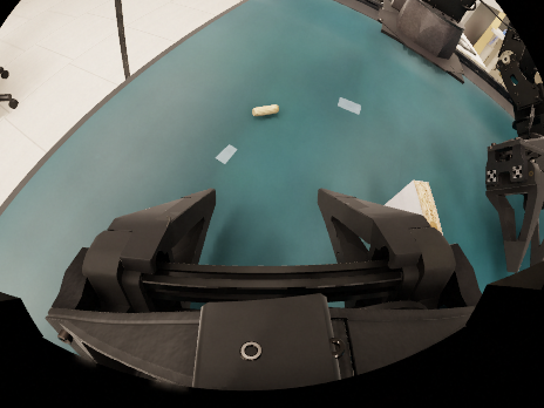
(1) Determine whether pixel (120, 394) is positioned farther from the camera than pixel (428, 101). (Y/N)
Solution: N
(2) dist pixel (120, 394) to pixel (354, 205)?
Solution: About 4.7 inches
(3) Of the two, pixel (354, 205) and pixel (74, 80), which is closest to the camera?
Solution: Pixel (354, 205)
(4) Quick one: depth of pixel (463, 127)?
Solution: About 13.7 inches
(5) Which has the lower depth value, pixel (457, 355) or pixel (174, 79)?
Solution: Pixel (457, 355)
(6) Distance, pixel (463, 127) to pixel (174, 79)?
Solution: About 16.1 inches
